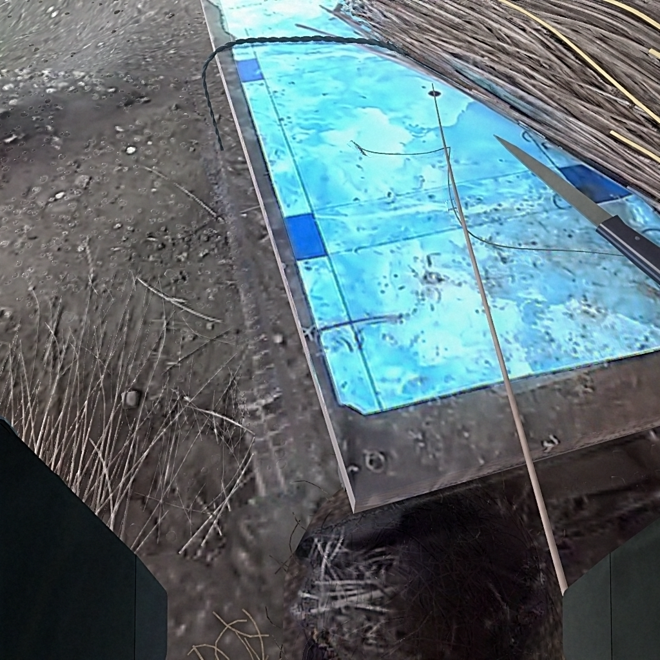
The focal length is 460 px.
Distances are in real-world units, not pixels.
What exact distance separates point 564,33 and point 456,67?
10.8 centimetres

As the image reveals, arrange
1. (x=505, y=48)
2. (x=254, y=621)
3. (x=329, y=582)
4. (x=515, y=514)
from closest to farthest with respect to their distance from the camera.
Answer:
(x=505, y=48) → (x=329, y=582) → (x=254, y=621) → (x=515, y=514)

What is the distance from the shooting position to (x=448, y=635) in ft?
1.575

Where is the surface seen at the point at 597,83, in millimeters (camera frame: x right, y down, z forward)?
(250, -231, 427)

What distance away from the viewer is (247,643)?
2.091 ft

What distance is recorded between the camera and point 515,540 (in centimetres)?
61.9

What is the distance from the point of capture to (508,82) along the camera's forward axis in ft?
1.505

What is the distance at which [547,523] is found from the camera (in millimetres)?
235

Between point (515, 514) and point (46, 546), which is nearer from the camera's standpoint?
point (46, 546)

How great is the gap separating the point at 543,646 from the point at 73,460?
75.4cm

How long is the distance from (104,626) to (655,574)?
73mm

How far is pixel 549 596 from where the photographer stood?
1.893ft

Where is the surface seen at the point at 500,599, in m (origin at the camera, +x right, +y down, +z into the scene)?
(0.194, 0.307, 0.520)

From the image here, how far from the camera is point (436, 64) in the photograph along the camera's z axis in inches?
19.48

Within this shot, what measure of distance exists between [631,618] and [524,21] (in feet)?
1.923

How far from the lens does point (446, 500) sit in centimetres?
62.7

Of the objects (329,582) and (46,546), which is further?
(329,582)
